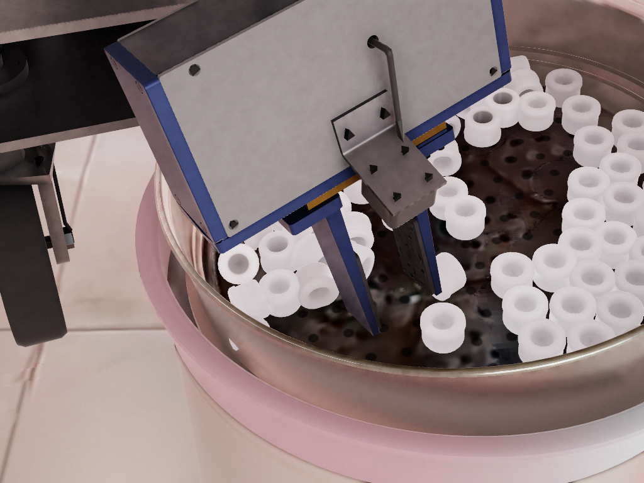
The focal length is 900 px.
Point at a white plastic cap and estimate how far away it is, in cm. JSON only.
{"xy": [317, 290], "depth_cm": 50.9}
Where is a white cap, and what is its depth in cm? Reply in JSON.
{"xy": [577, 117], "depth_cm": 57.3}
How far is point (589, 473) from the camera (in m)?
0.430
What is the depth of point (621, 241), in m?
0.504
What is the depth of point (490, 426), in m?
0.414
